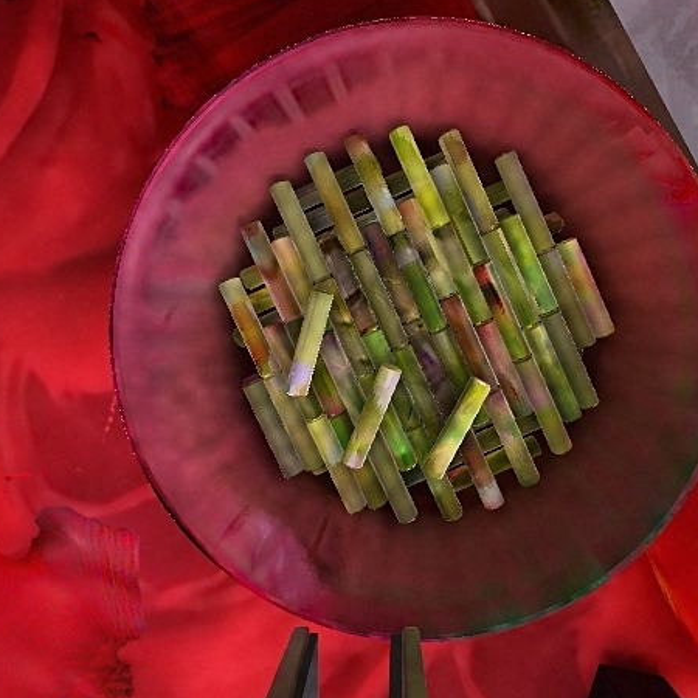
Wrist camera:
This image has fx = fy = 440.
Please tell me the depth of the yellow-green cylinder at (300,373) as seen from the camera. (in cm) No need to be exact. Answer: 15cm
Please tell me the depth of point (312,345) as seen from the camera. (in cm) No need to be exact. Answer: 15cm
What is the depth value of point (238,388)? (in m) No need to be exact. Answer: 0.17m
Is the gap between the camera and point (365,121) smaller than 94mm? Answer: no
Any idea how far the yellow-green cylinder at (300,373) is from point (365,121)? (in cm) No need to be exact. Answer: 9cm
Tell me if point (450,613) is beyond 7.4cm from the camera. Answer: yes
